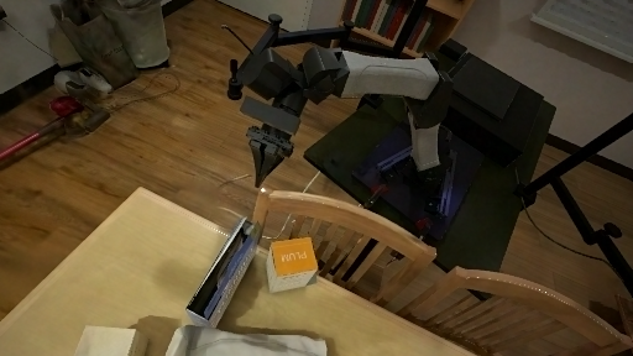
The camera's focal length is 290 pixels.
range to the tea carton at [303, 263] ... 59.3 cm
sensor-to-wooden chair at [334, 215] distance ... 74.3 cm
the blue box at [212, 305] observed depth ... 50.0 cm
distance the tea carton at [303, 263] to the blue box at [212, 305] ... 18.3 cm
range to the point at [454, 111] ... 105.3 cm
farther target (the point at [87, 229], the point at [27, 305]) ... the point at [87, 229]
